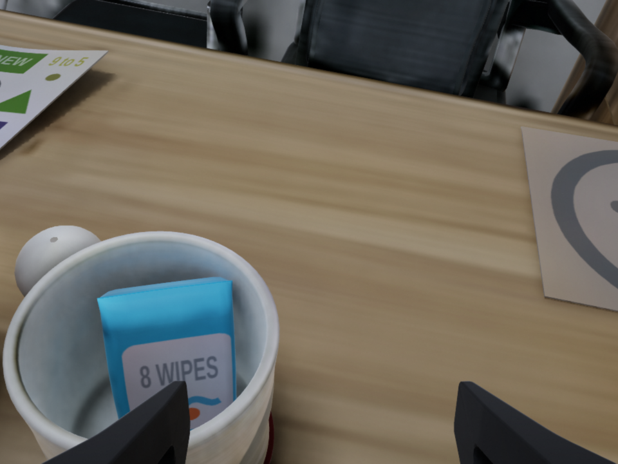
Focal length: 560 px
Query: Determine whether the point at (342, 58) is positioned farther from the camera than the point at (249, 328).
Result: yes
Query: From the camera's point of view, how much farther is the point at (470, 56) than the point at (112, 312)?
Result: 81.1 centimeters
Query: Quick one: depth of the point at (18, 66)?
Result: 44.2 centimeters
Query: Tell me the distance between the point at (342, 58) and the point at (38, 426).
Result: 96.0 centimeters
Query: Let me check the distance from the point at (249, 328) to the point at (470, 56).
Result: 91.5 centimeters
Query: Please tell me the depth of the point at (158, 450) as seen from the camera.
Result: 10.5 centimeters
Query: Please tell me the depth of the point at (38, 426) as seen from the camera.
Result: 16.5 centimeters
